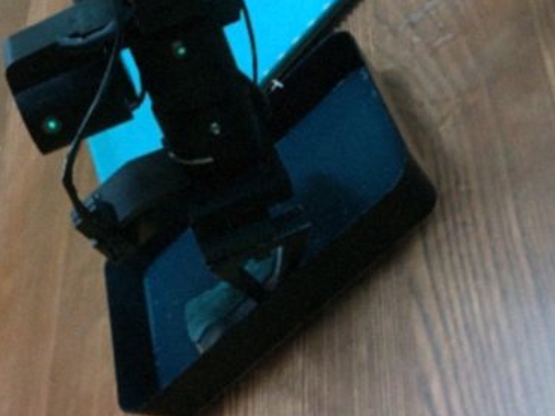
The z-distance from the camera to pixel (147, 214) is 73.0 cm.
The depth of pixel (452, 144) is 74.9 cm.
Ranking pixel (96, 307) and pixel (483, 324) by depth, the farther comes out as pixel (96, 307).
From the camera's viewpoint, the farther of pixel (156, 357) and pixel (176, 8) is pixel (156, 357).
The straight-line distance between pixel (486, 288) and pixel (176, 8) is 23.4 cm.
